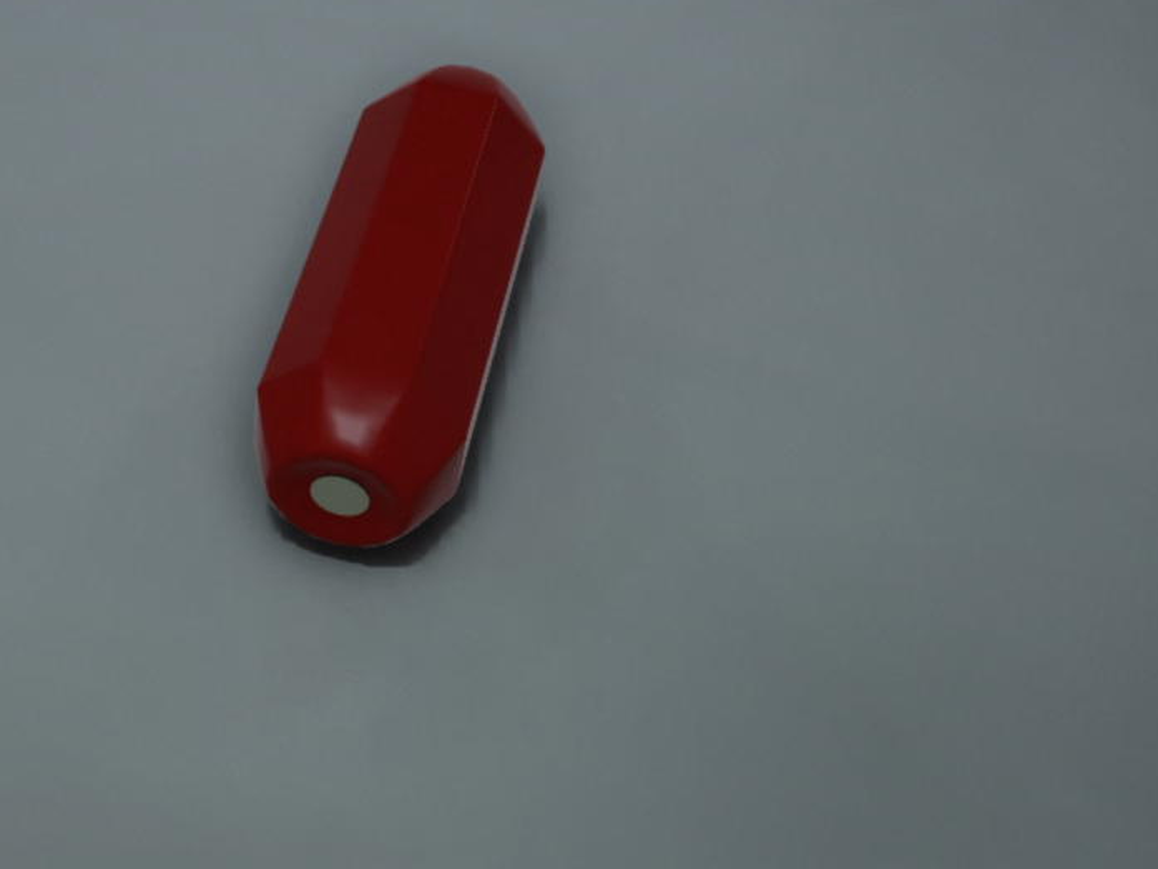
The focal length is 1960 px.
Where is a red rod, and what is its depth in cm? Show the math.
Location: (387, 354)
Edges: (299, 277), (499, 332)
Size in the image = √((499 - 299)² + (332 - 277)²) = 207 px
Actual size ≈ 1.9 cm
Distance = focal length × actual size / size in the image = 1960 × 1.9 / 207 = 18.0 cm
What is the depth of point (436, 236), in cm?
17.5
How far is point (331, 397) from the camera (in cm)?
16.3
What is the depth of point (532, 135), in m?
0.191
